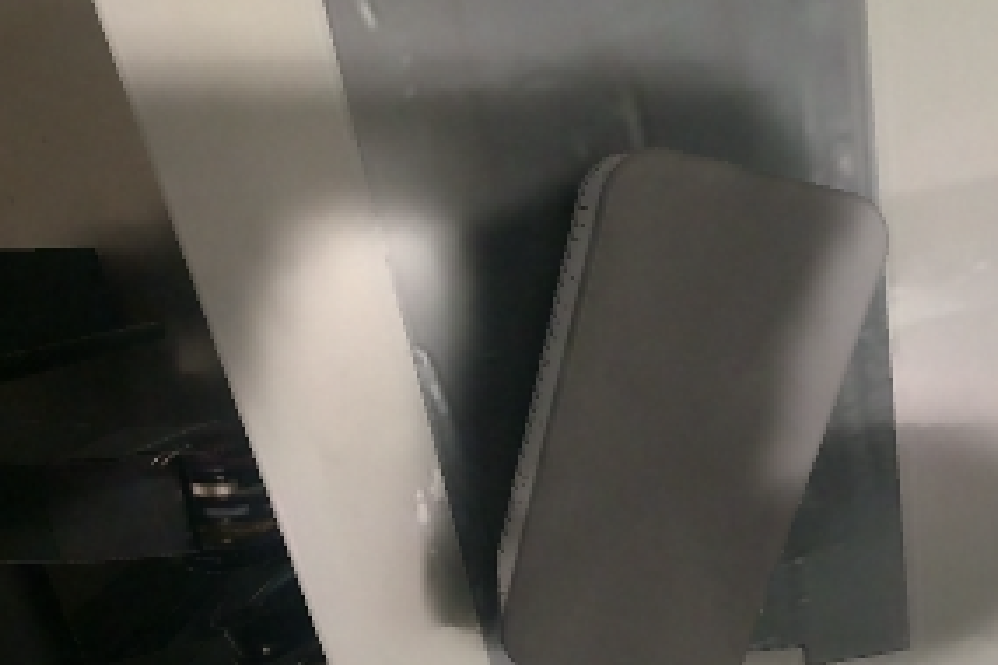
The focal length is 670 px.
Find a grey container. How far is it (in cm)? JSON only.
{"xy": [719, 278], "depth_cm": 18.0}
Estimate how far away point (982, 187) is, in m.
0.227
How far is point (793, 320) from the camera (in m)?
0.183
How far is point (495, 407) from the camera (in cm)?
24.9
